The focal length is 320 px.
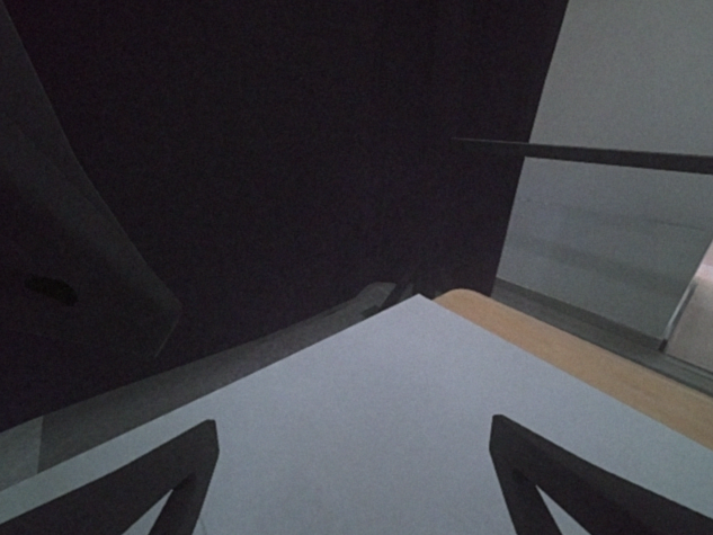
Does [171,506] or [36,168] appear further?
[171,506]

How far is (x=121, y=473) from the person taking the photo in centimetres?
6.9

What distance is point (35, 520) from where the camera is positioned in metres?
0.054

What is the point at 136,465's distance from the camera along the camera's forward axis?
0.237 ft

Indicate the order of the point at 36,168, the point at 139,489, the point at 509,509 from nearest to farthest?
the point at 36,168
the point at 139,489
the point at 509,509

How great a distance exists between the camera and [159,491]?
0.245 feet

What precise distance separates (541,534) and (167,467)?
3.67 inches

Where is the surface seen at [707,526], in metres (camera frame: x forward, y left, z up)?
(0.049, -0.054, -0.040)

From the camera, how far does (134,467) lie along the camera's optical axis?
2.80 inches

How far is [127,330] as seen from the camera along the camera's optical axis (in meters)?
0.059

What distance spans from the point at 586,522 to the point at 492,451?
0.132 feet

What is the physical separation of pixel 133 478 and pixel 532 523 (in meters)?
0.094

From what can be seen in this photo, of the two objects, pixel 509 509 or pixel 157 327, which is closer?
pixel 157 327

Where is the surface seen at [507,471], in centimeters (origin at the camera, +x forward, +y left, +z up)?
(9.1, -4.3, -5.8)

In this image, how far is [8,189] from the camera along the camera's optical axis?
0.045 m

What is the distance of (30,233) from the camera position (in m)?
0.048

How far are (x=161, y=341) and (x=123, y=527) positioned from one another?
0.039 m

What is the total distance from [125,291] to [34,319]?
0.067 ft

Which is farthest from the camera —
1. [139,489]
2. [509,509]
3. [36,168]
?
[509,509]

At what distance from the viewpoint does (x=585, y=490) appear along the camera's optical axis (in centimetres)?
6.1

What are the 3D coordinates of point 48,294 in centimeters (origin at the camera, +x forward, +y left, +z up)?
(5.8, 5.5, -0.5)
